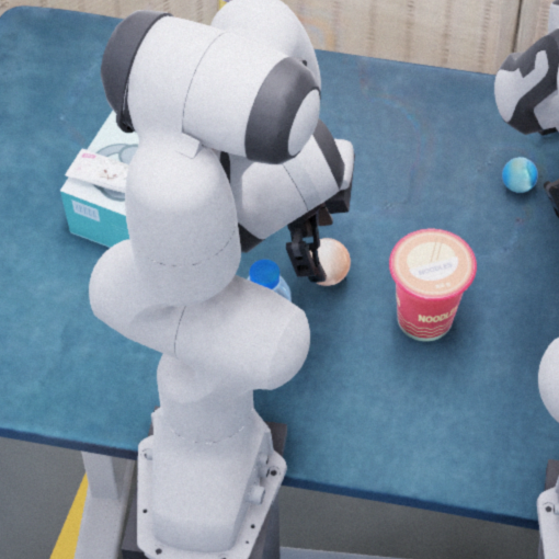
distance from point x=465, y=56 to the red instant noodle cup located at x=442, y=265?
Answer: Around 0.84 m, point to point.
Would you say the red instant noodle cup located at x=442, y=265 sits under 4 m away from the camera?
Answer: Yes.
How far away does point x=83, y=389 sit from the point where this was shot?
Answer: 2.32 m or so.
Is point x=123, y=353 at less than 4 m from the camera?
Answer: Yes.
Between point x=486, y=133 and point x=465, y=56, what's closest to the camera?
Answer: It looks like point x=486, y=133 is nearer.
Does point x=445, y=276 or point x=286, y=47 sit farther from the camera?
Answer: Point x=445, y=276 is further.
